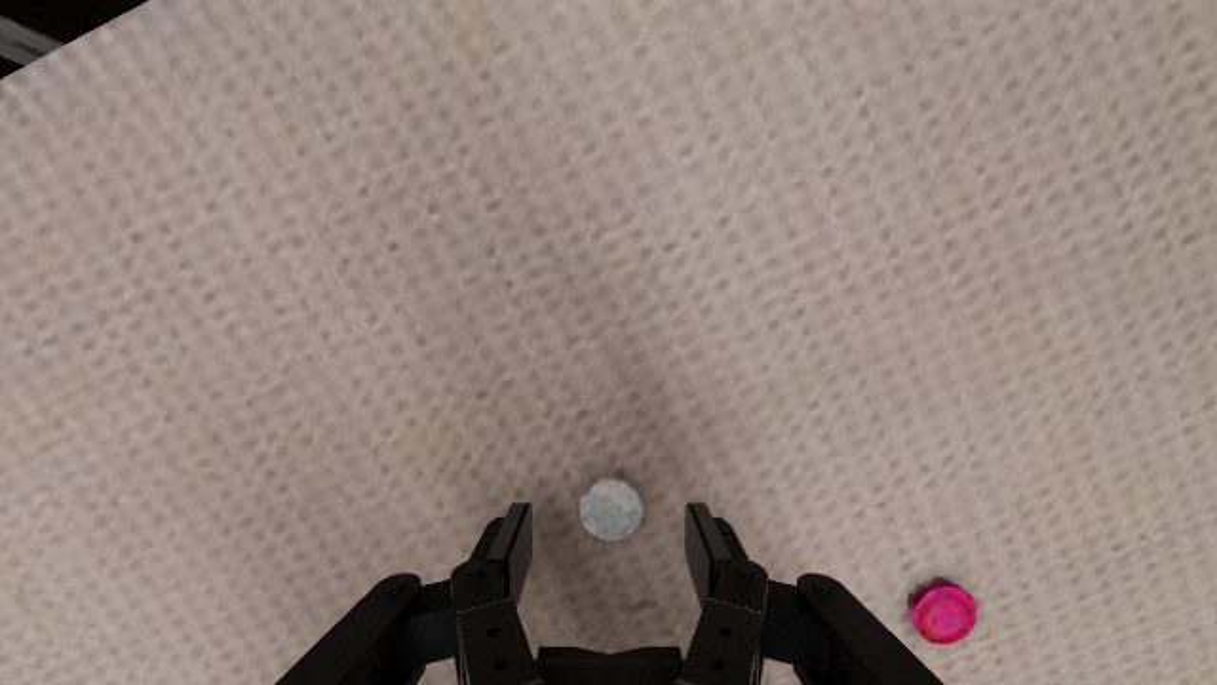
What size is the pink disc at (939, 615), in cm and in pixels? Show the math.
Physical size: about 2.9 cm
Endpoints: (920, 636), (965, 590)
Apparent size = sqrt((965 - 920)^2 + (636 - 590)^2) = 64 px
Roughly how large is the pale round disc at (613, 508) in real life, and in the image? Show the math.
Physical size: about 2.7 cm
Endpoints: (580, 508), (642, 508)
Apparent size = 642 - 580 = 62 px
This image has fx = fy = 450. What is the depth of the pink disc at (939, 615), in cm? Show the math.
Distance from the camera = focal length * physical size / apparent size = 450 * 2.9 / 64 = 20.4 cm
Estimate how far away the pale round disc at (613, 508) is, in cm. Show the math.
Distance from the camera = focal length * physical size / apparent size = 450 * 2.7 / 62 = 19.6 cm
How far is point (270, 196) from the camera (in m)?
0.187
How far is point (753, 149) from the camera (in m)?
0.186
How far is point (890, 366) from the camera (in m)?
0.197
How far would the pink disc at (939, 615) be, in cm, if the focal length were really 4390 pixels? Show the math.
Distance from the camera = focal length * physical size / apparent size = 4390 * 2.9 / 64 = 198.9 cm
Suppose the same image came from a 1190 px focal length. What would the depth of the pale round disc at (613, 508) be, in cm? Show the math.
Distance from the camera = focal length * physical size / apparent size = 1190 * 2.7 / 62 = 51.8 cm
